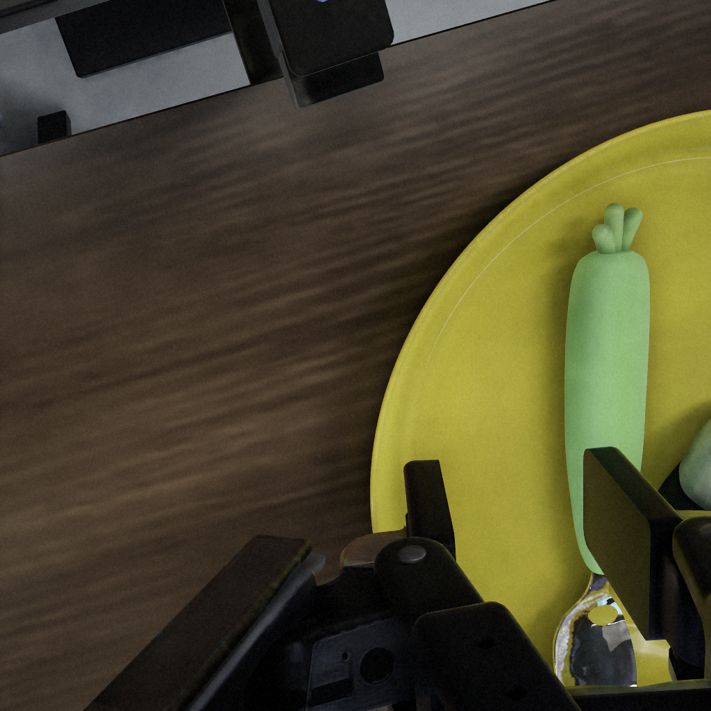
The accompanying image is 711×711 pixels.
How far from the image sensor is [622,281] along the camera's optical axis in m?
0.191

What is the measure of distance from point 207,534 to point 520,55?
0.149 meters

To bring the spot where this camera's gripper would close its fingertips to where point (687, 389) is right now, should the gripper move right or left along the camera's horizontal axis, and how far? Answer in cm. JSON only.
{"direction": "right", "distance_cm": 5.9}

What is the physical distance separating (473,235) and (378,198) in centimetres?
2.7

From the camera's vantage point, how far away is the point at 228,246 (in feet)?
0.655

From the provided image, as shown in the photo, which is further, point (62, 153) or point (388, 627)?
point (62, 153)

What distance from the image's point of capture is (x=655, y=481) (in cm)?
22.6

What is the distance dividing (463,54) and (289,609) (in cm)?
14.3

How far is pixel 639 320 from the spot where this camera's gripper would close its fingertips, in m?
0.060

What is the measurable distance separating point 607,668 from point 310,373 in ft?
0.417

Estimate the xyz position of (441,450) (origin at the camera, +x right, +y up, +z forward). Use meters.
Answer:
(0.023, -0.026, 0.217)

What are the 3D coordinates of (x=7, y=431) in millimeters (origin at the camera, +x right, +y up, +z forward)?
(-89, -19, 204)

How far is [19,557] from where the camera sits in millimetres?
214

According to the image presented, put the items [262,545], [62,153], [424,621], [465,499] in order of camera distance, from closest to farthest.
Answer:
[424,621] → [262,545] → [62,153] → [465,499]

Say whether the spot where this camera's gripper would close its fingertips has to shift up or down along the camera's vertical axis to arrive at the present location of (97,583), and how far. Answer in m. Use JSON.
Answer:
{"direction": "down", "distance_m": 0.033}

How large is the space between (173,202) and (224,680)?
0.129 meters

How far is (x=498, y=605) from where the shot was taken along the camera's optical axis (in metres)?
0.099

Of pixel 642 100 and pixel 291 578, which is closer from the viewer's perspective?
pixel 291 578

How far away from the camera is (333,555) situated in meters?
0.226

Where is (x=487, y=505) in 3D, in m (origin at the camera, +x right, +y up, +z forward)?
(0.037, -0.042, 0.222)

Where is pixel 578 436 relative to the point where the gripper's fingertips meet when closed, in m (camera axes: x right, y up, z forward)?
(0.025, 0.008, 0.037)

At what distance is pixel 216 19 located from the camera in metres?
0.793

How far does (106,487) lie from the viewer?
21.2 cm

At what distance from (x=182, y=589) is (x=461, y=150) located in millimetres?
140

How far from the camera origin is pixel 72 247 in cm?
19.5

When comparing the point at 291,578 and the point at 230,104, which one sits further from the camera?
the point at 230,104

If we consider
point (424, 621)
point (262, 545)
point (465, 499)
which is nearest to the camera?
point (424, 621)
